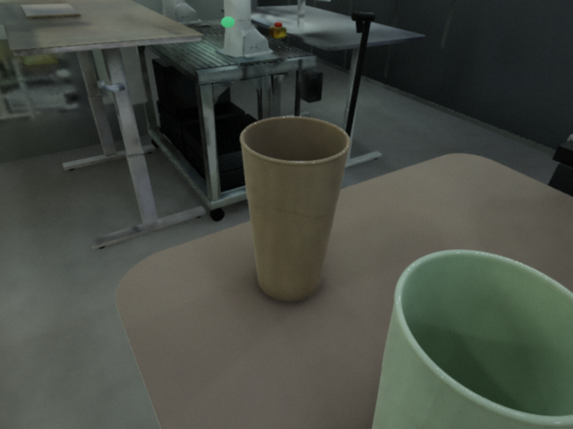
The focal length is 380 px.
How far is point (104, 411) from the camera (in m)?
1.176
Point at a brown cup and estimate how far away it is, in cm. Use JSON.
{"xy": [291, 196], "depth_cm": 28.5}
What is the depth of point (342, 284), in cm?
39.2
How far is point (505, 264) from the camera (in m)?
0.192
